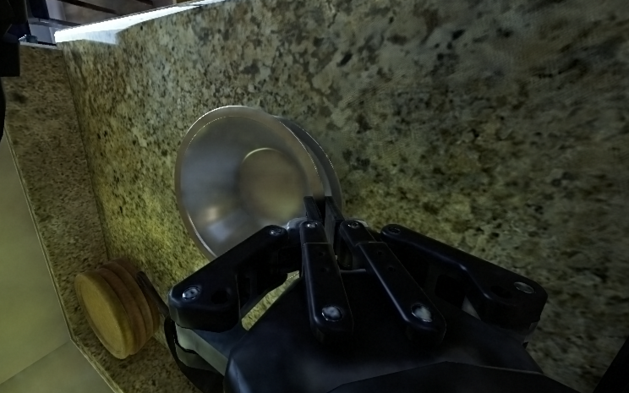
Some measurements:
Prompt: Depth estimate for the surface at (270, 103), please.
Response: 24.1 centimeters

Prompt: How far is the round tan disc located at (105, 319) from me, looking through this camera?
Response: 46.8 centimeters

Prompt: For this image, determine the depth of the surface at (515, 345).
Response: 8.1 centimeters

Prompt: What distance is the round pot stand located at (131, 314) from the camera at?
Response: 44.4 centimeters

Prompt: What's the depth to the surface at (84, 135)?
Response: 43.3 centimeters

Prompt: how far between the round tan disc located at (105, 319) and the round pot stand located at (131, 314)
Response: 8.4 centimeters

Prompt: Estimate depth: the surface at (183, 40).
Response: 26.0 centimeters

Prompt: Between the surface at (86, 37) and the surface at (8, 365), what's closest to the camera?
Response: the surface at (86, 37)

